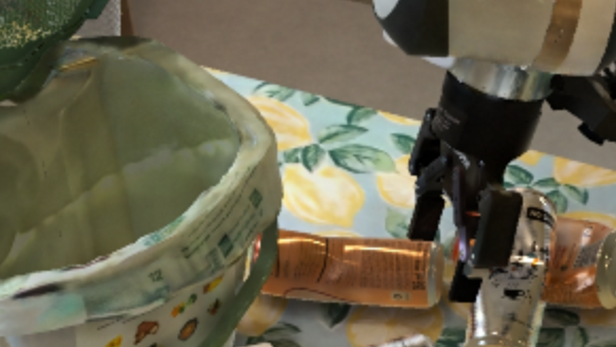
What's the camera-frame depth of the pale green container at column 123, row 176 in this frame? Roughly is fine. 2.5 m
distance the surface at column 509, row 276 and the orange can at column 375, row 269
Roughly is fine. 0.1 m
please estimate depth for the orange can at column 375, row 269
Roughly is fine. 2.6 m
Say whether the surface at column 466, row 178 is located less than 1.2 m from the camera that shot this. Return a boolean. False
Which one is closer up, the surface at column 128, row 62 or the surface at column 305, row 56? The surface at column 128, row 62
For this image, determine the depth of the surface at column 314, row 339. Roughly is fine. 2.6 m
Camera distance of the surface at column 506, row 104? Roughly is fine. 2.3 m
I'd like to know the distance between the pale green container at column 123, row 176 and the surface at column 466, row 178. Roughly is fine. 0.3 m
